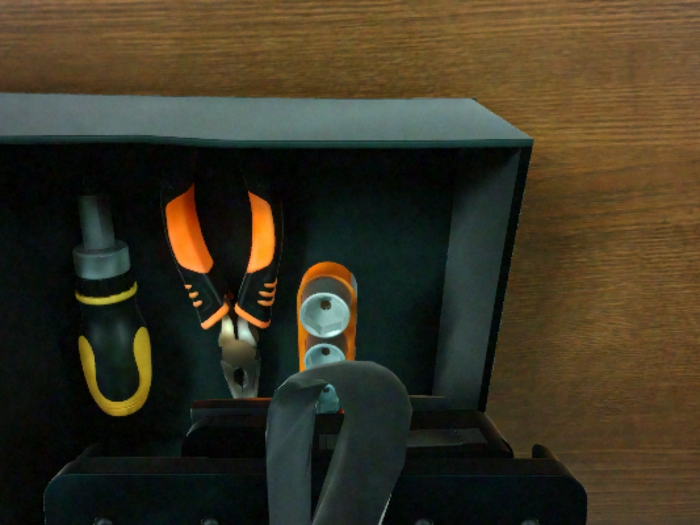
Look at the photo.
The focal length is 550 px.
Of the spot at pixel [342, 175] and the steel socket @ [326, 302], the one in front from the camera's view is the steel socket @ [326, 302].
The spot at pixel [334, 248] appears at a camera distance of 25.3 cm.
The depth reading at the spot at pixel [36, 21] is 21.2 cm.
